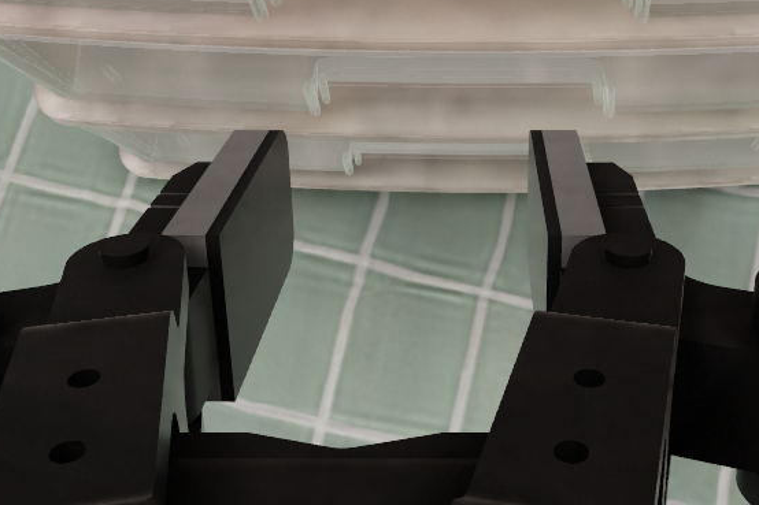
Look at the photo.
**In a straight line, how far is the spot at [136, 130] from the fingertips in m? Just the number.**
0.137

**In a straight line, how far is the spot at [424, 174] from the fingertips in m? Just the number.**
0.166

